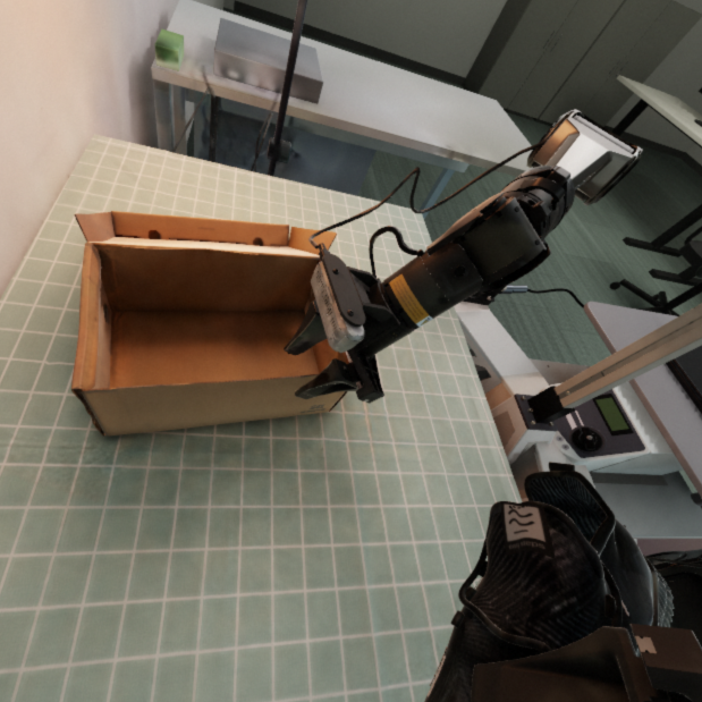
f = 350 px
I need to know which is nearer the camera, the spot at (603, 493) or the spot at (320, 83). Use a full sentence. Comparing how far the spot at (603, 493) and the spot at (320, 83) are from the camera, the nearer is the spot at (603, 493).
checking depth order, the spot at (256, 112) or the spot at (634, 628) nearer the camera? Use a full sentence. Between the spot at (256, 112) and the spot at (634, 628), the one more in the foreground is the spot at (634, 628).
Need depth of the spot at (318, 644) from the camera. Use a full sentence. Along the camera's viewing axis, the spot at (318, 644) is 35.9 centimetres out.
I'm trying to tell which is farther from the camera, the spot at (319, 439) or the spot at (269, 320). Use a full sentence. Checking the spot at (319, 439) against the spot at (269, 320), the farther from the camera turns out to be the spot at (269, 320).
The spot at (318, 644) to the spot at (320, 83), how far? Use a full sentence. Measured point to point, the spot at (318, 644) and the spot at (320, 83) are 134.0 centimetres apart.
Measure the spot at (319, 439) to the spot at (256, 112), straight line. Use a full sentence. The spot at (319, 439) and the spot at (256, 112) sit about 155.5 centimetres from each other.
